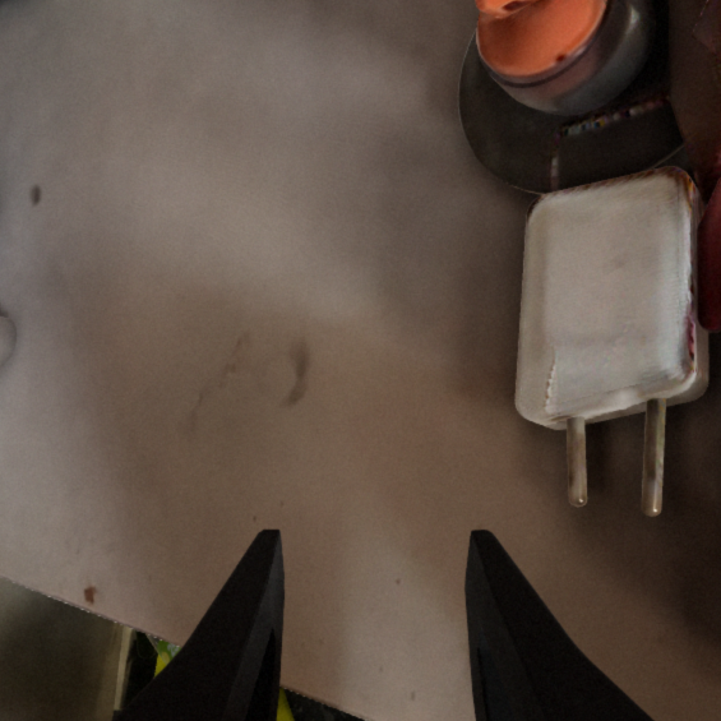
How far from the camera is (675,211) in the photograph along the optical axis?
0.183 metres

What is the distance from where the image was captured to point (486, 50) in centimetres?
19.5

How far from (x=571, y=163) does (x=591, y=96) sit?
2.0cm

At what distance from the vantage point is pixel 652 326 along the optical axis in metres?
0.180

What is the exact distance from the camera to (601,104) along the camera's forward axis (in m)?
0.213

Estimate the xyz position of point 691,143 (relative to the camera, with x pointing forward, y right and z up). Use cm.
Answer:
(19.1, 8.1, 5.3)

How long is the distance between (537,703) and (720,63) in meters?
0.169

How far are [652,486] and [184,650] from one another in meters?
0.125

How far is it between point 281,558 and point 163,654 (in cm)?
68.6

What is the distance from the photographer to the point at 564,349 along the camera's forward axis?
19.2cm

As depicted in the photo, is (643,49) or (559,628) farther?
(643,49)

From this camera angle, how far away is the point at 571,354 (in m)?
0.190

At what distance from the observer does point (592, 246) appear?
193 mm

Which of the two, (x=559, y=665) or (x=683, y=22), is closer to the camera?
(x=559, y=665)

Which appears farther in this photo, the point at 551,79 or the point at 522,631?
the point at 551,79

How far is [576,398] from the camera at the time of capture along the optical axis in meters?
0.187

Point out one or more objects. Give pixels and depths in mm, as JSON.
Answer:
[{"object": "white adapter", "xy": [641, 226], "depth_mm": 187}]

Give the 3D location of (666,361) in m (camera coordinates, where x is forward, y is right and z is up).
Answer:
(0.176, 0.070, 0.000)
